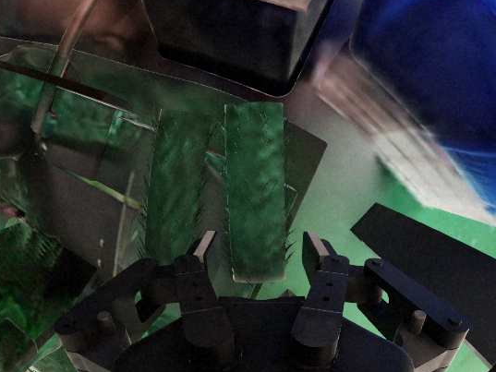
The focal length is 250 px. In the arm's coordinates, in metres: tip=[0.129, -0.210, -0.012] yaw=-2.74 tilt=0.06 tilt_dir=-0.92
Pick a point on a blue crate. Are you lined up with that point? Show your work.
Blue crate: at (425, 19)
Going straight down, the gripper lands at: (262, 230)
Error right in the picture ≈ 0.186 m
Error up in the picture ≈ 0.230 m
Picture right, in the arm's axes = (cos(yaw), sin(yaw)) = (cos(-2.74), sin(-2.74)) = (-0.920, -0.391)
Picture up, in the arm's axes = (-sin(yaw), cos(yaw)) = (0.391, -0.920)
Move = error right × picture right + error up × picture up = 0.186 × (-0.920, -0.391) + 0.230 × (0.391, -0.920) = (-0.081, -0.284) m
Goal = tip + move = (0.129, -0.210) + (-0.081, -0.284) = (0.048, -0.494) m
Distance to move = √((-0.081)² + (-0.284)²) = 0.295 m
Lined up (within 0.02 m)? 0.295 ≥ 0.02, so no
